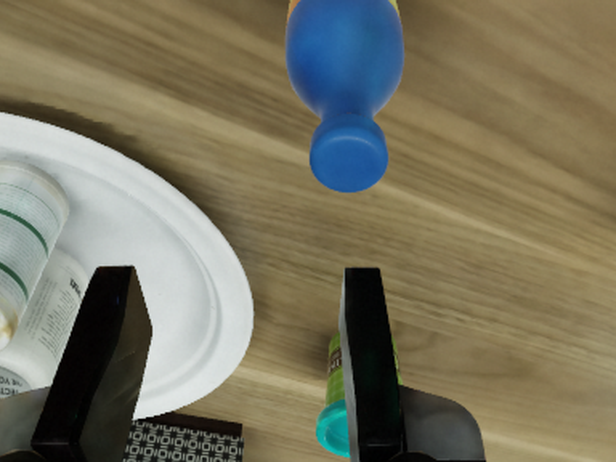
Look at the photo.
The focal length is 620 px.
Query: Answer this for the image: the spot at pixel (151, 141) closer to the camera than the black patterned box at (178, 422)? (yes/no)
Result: yes
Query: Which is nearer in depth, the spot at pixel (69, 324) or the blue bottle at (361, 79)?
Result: the blue bottle at (361, 79)
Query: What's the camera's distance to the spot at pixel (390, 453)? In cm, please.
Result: 9.2cm
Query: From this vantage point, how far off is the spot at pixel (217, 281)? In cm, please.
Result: 28.8cm
